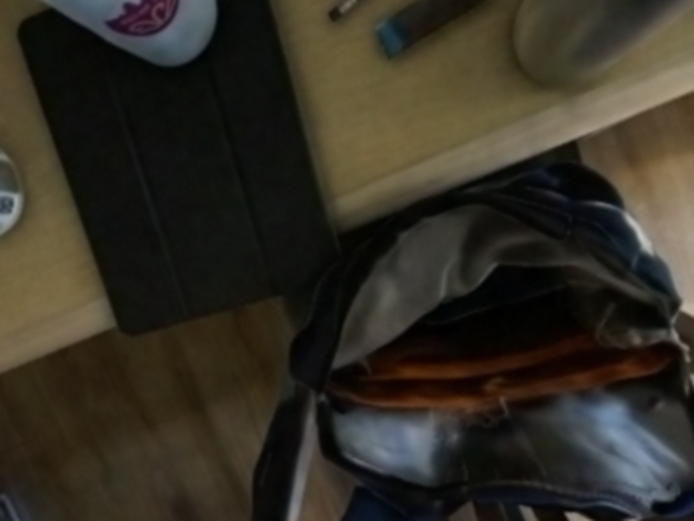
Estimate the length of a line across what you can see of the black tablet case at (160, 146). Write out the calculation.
Actual size ≈ 19.3 cm
Endpoints: (65, 178), (299, 100)
Size in the image = √((299 - 65)² + (178 - 100)²) = 247 px
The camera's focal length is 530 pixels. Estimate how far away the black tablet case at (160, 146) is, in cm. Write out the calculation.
Distance = focal length · actual size / size in the image = 530 · 19.3 / 247 = 41.4 cm
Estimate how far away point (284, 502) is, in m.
0.481
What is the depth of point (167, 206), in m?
0.408
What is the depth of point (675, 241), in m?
1.076
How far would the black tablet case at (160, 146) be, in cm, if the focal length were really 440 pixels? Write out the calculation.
Distance = focal length · actual size / size in the image = 440 · 19.3 / 247 = 34.4 cm
